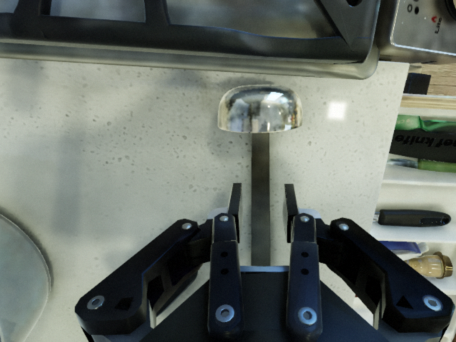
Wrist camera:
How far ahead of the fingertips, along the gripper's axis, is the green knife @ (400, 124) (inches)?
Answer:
7.6 in
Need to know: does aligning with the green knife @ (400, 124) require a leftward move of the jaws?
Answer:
no
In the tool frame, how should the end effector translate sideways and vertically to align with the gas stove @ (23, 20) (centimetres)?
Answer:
left 13.1 cm, then up 10.7 cm
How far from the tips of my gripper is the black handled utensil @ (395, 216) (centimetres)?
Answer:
29.7 cm
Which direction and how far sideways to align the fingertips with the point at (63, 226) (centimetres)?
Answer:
left 18.3 cm
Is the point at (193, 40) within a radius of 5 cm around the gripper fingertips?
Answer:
no
